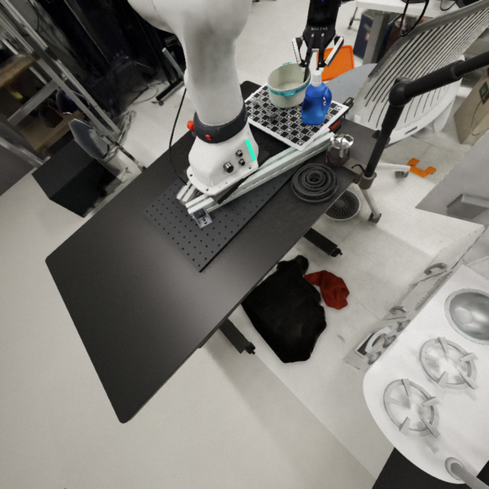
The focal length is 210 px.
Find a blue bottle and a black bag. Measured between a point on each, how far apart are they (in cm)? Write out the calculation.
Blue bottle: at (313, 113), depth ~ 56.8 cm
Black bag: at (279, 309), depth ~ 116.0 cm
Offset across the image ~ 71.1 cm
Depth offset = 116.0 - 56.8 = 59.2 cm
Distance = sqrt(offset across the image**2 + depth offset**2) = sqrt(71.1**2 + 59.2**2) = 92.5 cm
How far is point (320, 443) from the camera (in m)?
0.967
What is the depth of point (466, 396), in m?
0.591
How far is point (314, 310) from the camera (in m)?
1.109
